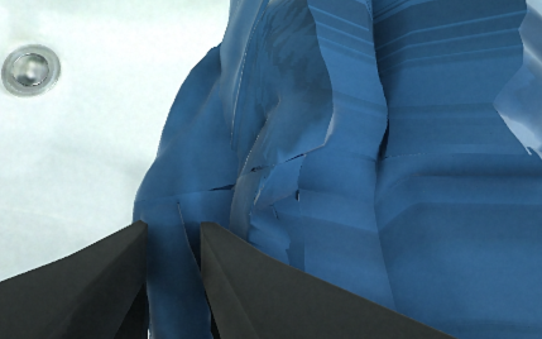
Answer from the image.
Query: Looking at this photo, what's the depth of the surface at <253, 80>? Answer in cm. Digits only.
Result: 7.2
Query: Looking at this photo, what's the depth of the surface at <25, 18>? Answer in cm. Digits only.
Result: 28.9
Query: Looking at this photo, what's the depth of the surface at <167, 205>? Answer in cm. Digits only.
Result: 7.0
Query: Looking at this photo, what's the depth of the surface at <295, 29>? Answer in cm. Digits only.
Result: 6.5
